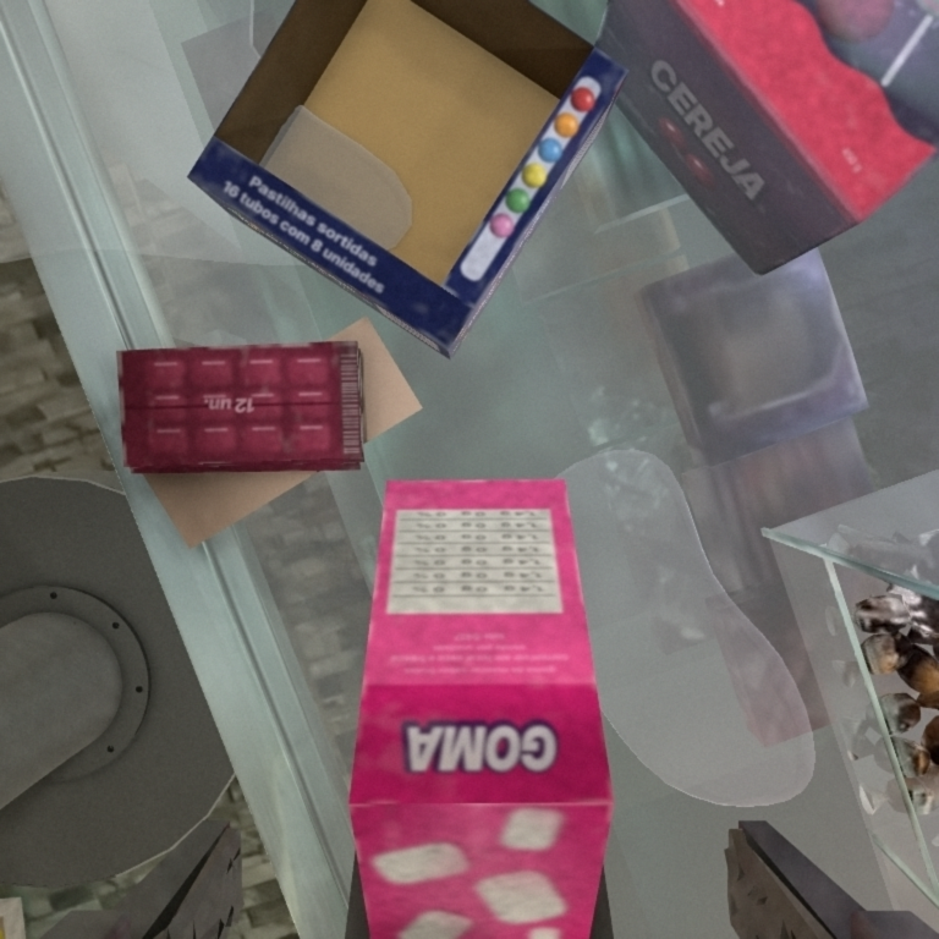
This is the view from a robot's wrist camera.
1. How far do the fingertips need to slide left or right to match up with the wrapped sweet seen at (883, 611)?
Right 17.6 cm
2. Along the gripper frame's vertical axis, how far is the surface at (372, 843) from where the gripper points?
Down 1.4 cm
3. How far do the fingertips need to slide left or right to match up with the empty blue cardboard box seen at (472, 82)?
Left 0.1 cm
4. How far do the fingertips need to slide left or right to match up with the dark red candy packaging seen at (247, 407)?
Left 9.6 cm
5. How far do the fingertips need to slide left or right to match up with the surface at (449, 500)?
Left 0.8 cm
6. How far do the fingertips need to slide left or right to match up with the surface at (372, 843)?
Left 2.3 cm
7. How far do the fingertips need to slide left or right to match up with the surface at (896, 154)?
Right 13.4 cm
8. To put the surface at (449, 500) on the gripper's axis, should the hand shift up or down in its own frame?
Up
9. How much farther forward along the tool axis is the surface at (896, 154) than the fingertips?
Approximately 12.9 cm
